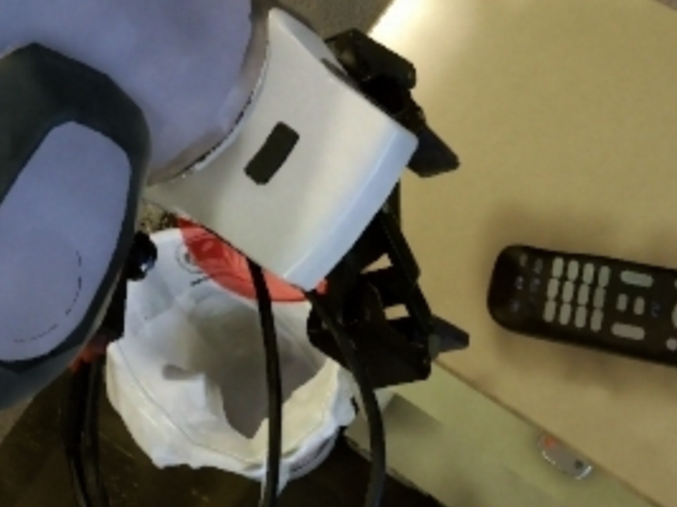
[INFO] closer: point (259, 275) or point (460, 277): point (259, 275)
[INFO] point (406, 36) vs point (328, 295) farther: point (406, 36)
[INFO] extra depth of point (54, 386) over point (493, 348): 80.2 cm
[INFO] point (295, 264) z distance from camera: 38.1 cm
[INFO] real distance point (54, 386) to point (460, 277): 90.4 cm
